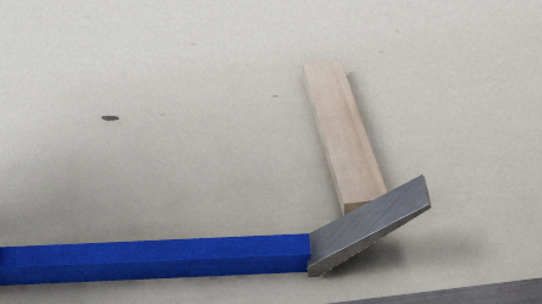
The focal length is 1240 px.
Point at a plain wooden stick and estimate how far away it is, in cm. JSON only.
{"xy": [361, 186], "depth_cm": 46.0}
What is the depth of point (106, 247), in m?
0.430
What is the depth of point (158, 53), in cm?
57.3
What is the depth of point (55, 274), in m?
0.424
